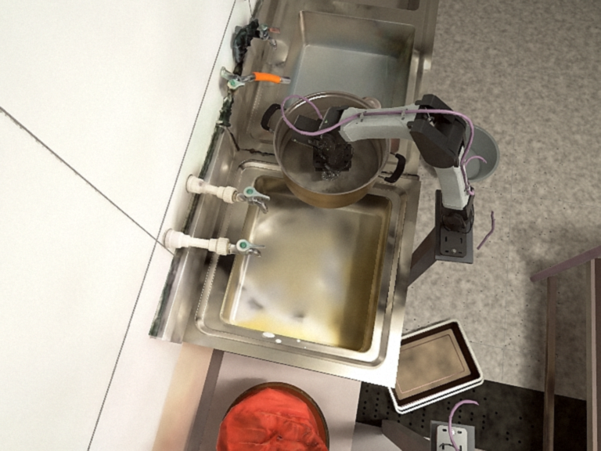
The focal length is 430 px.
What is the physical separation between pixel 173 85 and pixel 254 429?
106.4 centimetres

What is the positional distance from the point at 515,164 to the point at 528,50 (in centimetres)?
77.0

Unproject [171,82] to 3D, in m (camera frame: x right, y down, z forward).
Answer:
(-0.268, -0.297, 0.887)

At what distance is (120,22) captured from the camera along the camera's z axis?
0.672 m

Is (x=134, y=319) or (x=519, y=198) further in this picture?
(x=519, y=198)

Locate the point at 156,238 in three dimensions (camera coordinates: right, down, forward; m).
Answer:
(-0.319, 0.029, 0.947)

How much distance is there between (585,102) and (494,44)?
612mm

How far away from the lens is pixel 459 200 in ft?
3.304

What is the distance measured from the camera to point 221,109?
4.006 ft

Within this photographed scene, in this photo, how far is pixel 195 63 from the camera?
98.7 centimetres

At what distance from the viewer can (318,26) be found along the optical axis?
5.036ft

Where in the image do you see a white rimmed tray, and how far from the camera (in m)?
(444, 358), 1.938 m

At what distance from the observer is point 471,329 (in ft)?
6.574

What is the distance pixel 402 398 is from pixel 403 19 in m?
1.539

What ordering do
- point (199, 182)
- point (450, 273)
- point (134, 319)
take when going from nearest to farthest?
point (134, 319), point (199, 182), point (450, 273)

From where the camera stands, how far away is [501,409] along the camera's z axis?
1888 millimetres

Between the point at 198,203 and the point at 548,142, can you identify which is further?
the point at 548,142

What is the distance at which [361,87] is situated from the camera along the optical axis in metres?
1.530
